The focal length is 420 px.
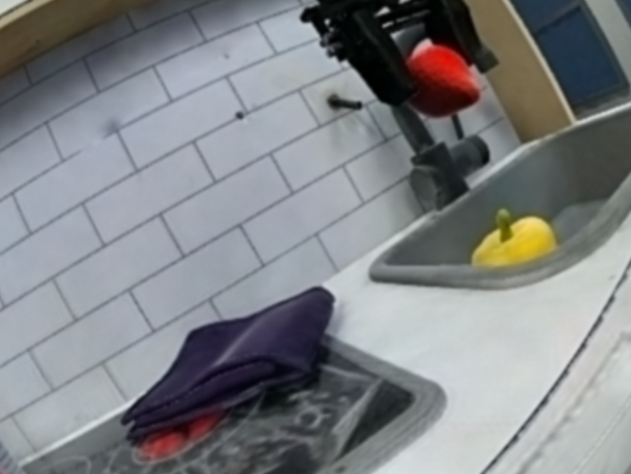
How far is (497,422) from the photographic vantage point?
8.5 centimetres

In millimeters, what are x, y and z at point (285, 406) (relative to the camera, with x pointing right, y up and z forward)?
(-11, -62, 145)

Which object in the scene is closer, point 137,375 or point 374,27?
point 374,27

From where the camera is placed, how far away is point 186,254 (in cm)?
30.1

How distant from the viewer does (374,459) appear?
0.306ft

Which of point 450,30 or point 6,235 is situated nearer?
point 450,30

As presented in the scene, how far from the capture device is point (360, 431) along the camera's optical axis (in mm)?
106

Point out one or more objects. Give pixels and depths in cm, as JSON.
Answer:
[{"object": "purple cloth", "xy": [191, 389], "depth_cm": 17.9}, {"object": "red strawberry", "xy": [436, 98], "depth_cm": 19.7}]

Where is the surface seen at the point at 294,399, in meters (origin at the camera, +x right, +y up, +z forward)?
(-0.008, -0.060, 0.147)

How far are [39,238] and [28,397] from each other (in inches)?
4.93

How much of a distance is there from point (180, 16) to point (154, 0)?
29 mm

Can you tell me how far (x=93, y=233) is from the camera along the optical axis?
0.281m

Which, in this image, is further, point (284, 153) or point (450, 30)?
point (284, 153)

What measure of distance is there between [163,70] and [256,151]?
3.99 inches

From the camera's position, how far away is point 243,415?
6.10 inches

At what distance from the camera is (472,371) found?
11.1 centimetres

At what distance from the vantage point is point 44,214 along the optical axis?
27.0 cm

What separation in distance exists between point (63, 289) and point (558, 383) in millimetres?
313
